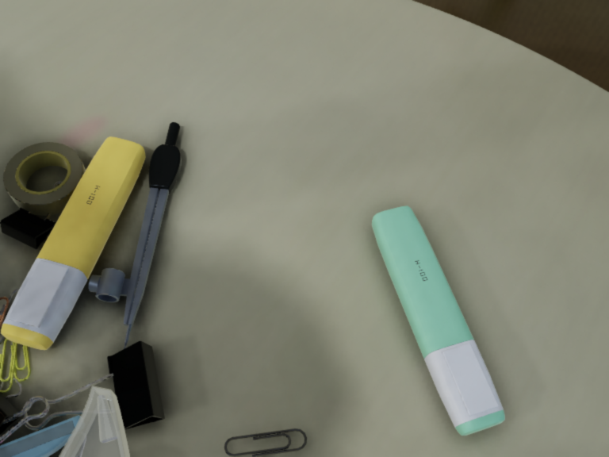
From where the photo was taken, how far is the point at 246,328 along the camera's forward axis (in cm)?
26.9

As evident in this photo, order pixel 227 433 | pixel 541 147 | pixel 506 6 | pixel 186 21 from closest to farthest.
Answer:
pixel 227 433, pixel 541 147, pixel 186 21, pixel 506 6

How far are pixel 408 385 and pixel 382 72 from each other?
19.2 centimetres

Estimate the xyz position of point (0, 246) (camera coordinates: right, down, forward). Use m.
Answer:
(-0.147, 0.009, 0.278)

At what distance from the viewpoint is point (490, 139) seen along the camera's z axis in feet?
1.107

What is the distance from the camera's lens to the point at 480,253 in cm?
30.0

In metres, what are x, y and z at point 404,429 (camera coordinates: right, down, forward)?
(0.044, 0.089, 0.254)

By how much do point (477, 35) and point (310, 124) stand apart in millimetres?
139

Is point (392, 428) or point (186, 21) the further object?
point (186, 21)

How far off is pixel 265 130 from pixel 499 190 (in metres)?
0.135

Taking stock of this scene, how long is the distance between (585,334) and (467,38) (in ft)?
0.664

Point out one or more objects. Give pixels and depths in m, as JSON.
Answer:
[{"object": "mint green highlighter", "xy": [427, 315], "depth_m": 0.264}, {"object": "drawing compass", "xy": [162, 174], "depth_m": 0.297}, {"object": "tape roll", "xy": [69, 159], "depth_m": 0.291}, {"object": "yellow highlighter", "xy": [86, 230], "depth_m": 0.269}, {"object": "black binder clip", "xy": [145, 397], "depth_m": 0.239}]

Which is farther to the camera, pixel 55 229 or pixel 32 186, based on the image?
pixel 32 186

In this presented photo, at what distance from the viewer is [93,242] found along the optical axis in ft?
0.879

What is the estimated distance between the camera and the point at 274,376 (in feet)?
0.852

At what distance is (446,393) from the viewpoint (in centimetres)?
25.0

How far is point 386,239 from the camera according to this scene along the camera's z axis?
0.926ft

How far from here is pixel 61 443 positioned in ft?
0.763
